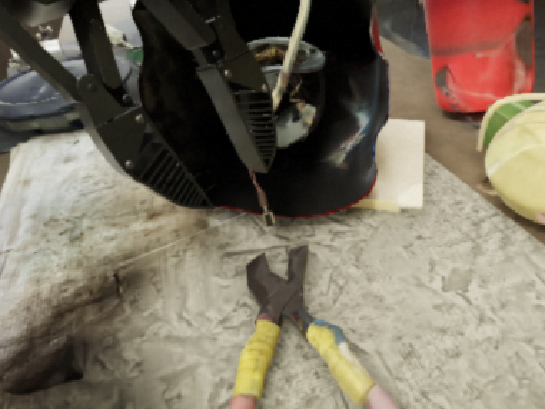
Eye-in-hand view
the spot at column 246, row 149 distance from viewpoint: 26 cm.
the spot at column 442, row 72 camera range: 48 cm.
the spot at column 262, row 296 camera range: 31 cm.
the spot at column 461, row 36 distance from lens: 44 cm.
the spot at column 286, row 95 range from camera: 38 cm.
shallower of the spot at column 356, row 366 and the spot at column 149, row 110: The spot at column 356, row 366.
3D distance between the spot at column 262, row 296 and the spot at column 149, row 110: 19 cm.
